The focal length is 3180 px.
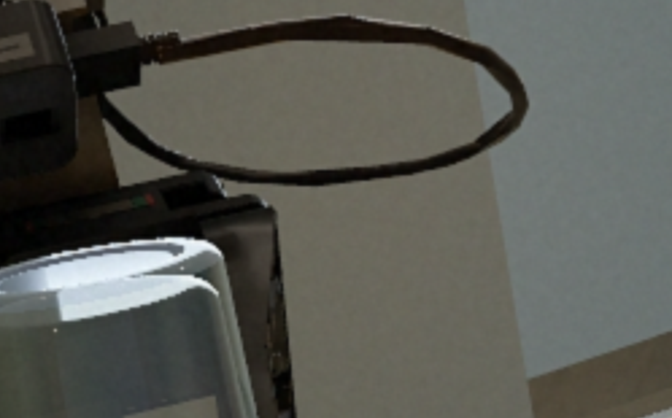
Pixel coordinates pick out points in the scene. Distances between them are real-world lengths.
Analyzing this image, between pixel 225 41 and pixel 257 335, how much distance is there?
2.92 inches

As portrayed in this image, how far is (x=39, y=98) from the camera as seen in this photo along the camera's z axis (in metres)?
0.765

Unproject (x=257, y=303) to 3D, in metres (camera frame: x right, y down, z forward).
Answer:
(-0.019, 0.023, 0.785)

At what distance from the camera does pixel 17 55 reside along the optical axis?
2.489ft

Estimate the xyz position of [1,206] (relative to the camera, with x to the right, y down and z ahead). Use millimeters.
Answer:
(-86, -1, 819)

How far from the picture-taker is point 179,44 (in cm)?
78.7

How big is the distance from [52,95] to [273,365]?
3.97 inches

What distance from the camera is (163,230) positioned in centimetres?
80.4

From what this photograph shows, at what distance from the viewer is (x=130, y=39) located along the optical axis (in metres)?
0.780

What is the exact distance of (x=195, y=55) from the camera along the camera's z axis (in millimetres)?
790

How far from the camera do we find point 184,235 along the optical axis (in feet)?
2.646

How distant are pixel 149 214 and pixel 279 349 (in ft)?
0.165

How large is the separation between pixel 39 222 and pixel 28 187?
1.6 cm

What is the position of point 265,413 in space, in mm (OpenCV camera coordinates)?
(-17, 49, 763)

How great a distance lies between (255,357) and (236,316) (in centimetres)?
1.3

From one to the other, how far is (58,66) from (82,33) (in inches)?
0.95

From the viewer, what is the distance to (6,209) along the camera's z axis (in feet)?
2.690

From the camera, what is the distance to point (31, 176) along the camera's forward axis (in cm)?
81.8
